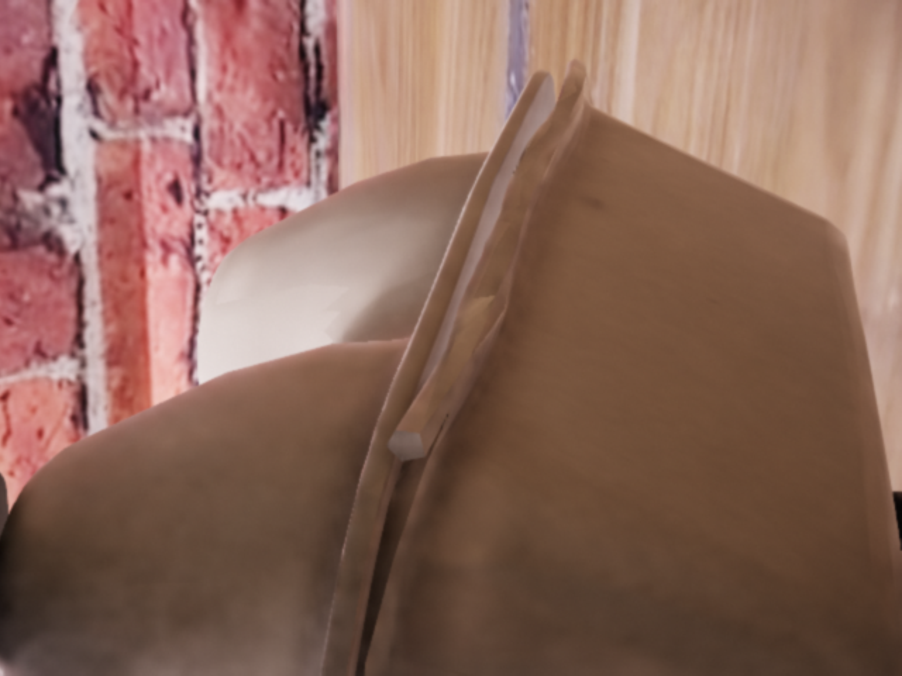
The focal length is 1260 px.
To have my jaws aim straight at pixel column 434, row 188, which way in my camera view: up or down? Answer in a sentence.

For the fingers to point right at pixel column 434, row 188, the wrist-cam view says move up.

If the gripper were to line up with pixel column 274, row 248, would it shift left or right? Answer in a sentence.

Relative to the end effector, pixel column 274, row 248 falls on the left.

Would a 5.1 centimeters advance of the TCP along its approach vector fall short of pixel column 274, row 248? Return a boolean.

False

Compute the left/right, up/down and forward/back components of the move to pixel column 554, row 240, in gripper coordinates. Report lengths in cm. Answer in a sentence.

Using the gripper's own axes, the move from the fingertips to pixel column 554, row 240 is 1.0 centimeters right, 2.5 centimeters up and 0.8 centimeters forward.

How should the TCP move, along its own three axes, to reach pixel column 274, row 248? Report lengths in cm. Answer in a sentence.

The TCP reaches pixel column 274, row 248 after a tool-frame translation of 1.6 centimeters left, 1.6 centimeters up and 3.5 centimeters forward.

